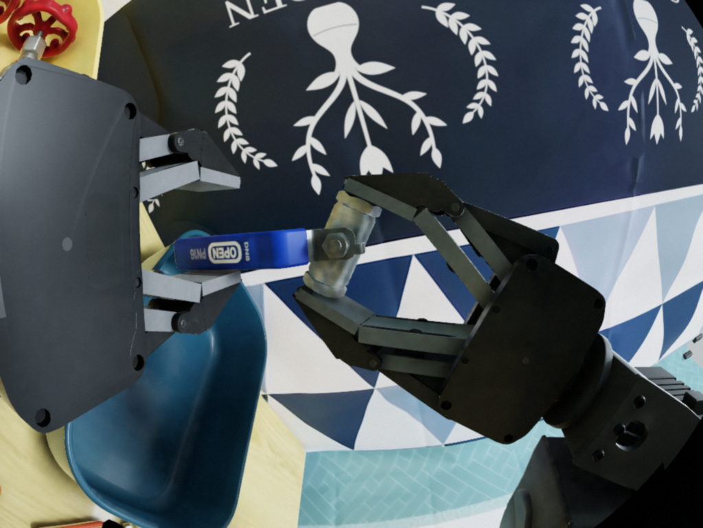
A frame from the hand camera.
In this photo, does the spot at pixel (515,223) lie less than 30cm from the point the shot was taken from? Reply YES or NO.
=> YES.
Estimate the distance that separates the spot at pixel (134,284) and the small silver ball valve @ (358,218).
=> 10.4cm.
I want to know how far the small silver ball valve @ (358,218) is from the camera.
=> 14.9cm.
